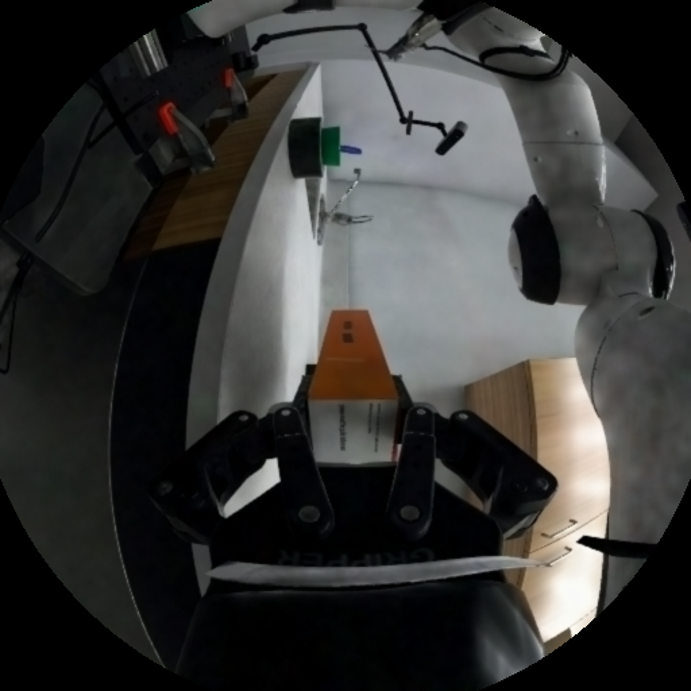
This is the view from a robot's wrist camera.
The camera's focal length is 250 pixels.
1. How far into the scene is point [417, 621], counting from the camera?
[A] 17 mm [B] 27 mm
A
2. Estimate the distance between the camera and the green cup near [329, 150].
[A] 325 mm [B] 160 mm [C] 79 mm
A
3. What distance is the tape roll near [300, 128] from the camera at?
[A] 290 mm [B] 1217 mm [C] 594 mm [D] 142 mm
A
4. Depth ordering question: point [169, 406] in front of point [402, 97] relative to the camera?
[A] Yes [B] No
A
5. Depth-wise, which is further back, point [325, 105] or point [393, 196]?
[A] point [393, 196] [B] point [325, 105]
A
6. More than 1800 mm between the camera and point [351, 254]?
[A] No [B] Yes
A
